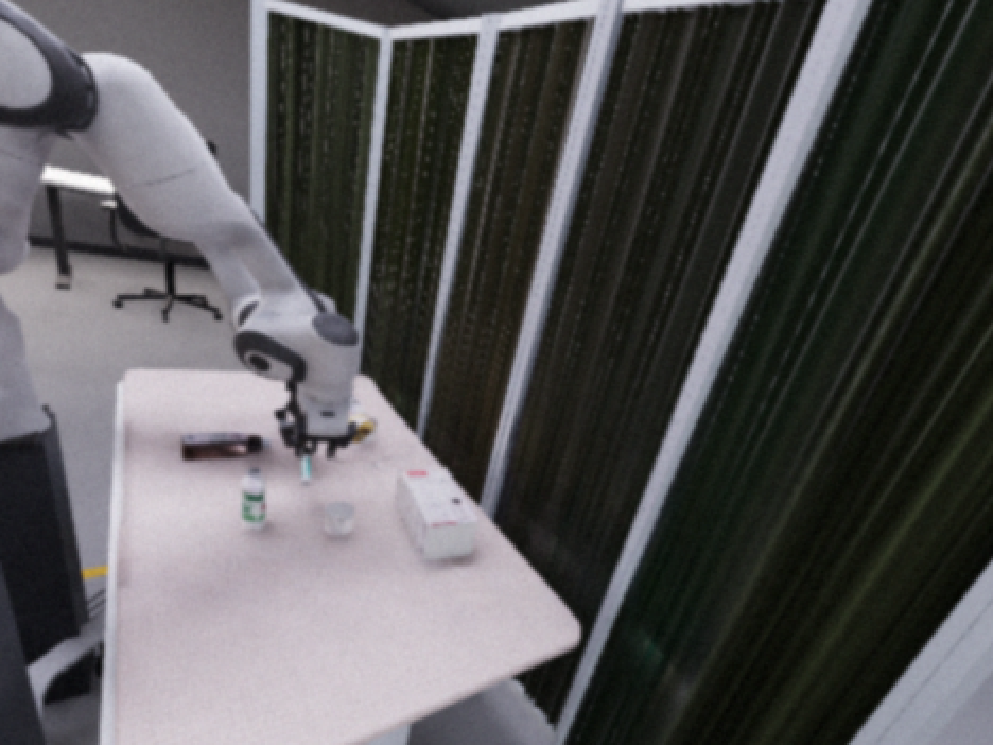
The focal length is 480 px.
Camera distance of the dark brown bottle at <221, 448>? The dark brown bottle at <221, 448> sits 101.5cm from the camera.
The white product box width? The real width of the white product box is roughly 13.2cm.
